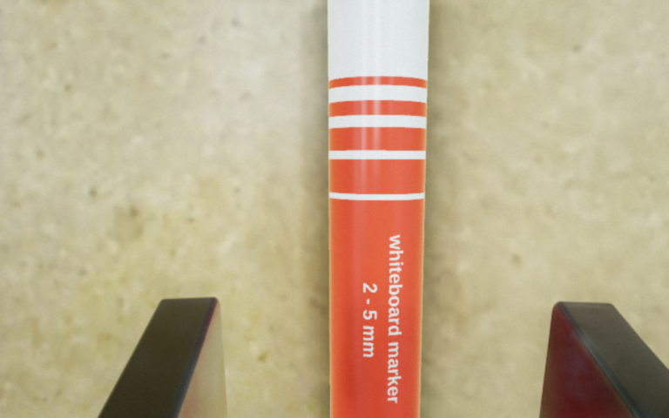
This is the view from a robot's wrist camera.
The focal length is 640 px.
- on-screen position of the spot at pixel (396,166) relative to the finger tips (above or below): above
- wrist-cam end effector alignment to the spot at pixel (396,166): right: 0.2 inches, up: 0.7 inches
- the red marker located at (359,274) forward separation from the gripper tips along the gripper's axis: 1.1 inches
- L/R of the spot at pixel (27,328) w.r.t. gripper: left
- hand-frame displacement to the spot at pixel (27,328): left: 2.7 inches, down: 0.7 inches, forward: 1.6 inches
